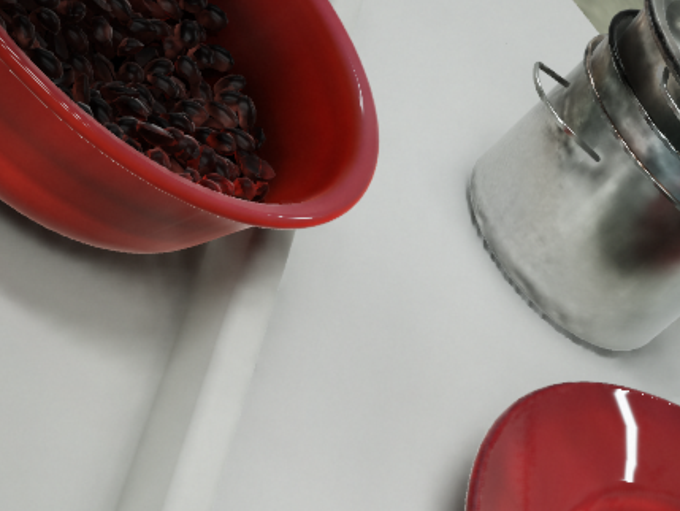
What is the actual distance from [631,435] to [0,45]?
279 millimetres

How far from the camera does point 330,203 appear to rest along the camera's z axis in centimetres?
63.1

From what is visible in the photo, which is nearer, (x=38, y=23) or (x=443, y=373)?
(x=38, y=23)

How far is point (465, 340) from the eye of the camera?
0.77 m

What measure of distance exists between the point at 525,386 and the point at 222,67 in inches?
6.07

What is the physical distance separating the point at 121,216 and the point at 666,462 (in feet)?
0.78

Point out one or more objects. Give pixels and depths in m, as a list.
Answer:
- steel canister [617, 242]: 0.792 m
- steel pot [639, 118]: 0.778 m

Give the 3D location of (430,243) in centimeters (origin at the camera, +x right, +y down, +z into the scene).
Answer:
(3.0, -0.4, 79.3)

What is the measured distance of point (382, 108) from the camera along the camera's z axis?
832mm

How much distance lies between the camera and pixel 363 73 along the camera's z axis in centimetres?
69.1

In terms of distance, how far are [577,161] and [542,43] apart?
18.2cm

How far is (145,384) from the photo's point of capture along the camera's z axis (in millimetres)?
626

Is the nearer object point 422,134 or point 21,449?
point 21,449

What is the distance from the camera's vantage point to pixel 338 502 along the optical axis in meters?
0.66

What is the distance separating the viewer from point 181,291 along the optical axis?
2.181 feet

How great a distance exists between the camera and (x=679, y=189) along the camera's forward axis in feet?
2.55

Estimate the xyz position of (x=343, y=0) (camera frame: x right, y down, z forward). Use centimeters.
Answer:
(0.1, -8.5, 79.3)

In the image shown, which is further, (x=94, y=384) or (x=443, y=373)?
(x=443, y=373)
